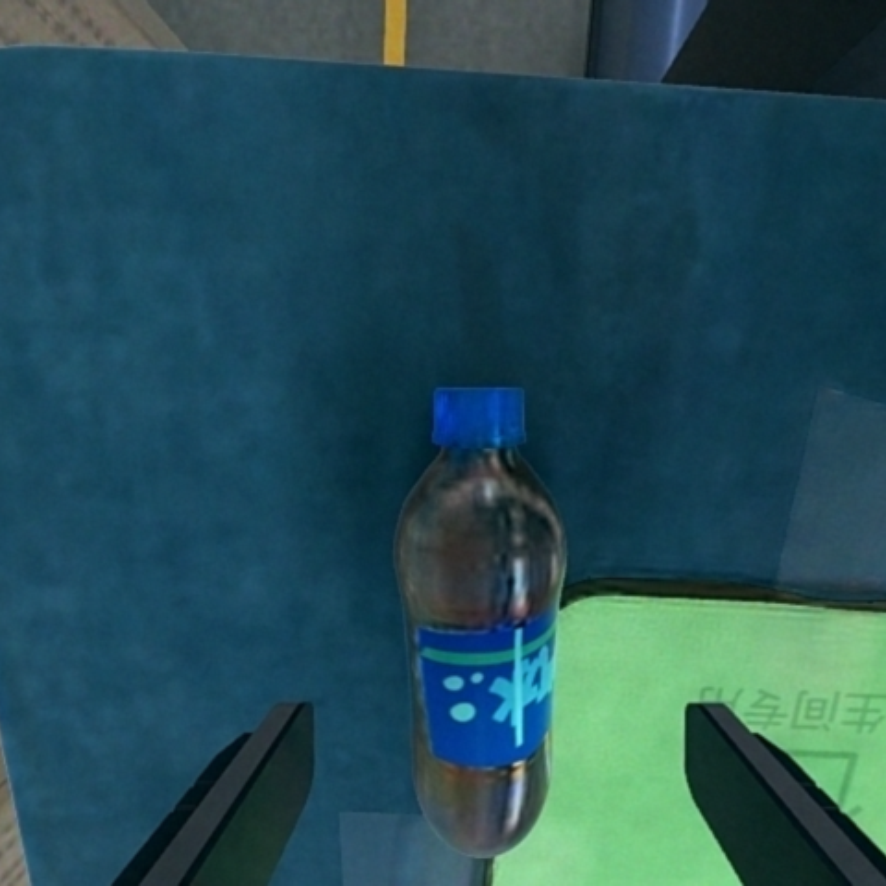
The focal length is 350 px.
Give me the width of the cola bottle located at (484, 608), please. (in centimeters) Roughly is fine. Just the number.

5

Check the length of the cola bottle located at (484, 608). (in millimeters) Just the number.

132

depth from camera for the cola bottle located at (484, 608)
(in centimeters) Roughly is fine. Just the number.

9

